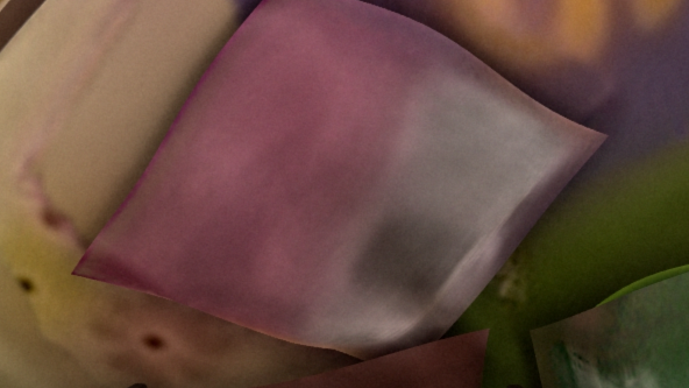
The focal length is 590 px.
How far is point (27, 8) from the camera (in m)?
0.10
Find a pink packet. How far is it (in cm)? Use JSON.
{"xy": [329, 121], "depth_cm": 9.4}
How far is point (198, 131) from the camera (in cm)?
9.6
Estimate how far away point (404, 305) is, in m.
0.11
